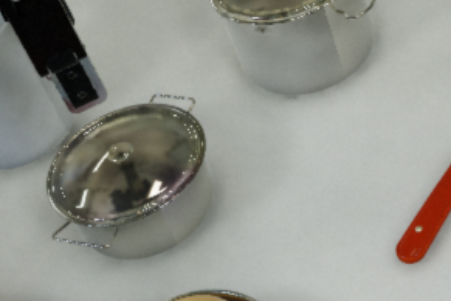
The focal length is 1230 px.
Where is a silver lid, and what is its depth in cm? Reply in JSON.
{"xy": [126, 151], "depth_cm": 71.3}
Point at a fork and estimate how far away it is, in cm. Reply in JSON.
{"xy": [414, 245], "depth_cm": 66.9}
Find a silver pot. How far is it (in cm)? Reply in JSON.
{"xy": [146, 241], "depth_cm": 70.8}
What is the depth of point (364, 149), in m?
0.74
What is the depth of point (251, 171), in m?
0.75
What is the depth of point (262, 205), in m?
0.73
